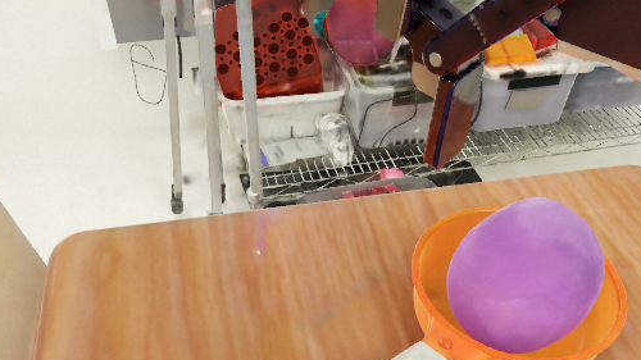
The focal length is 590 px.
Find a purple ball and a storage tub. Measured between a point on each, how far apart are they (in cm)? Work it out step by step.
Purple ball: pixel (518, 306), depth: about 21.9 cm
Storage tub: pixel (533, 109), depth: about 147.4 cm
Offset across the image: about 55.1 cm
Depth offset = 147.4 - 21.9 = 125.5 cm
Distance = sqrt(offset across the image^2 + depth offset^2) = sqrt(55.1^2 + 125.5^2) = 137.1 cm
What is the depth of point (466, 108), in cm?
21.4
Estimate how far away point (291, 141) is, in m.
1.410
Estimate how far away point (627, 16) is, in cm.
15.1
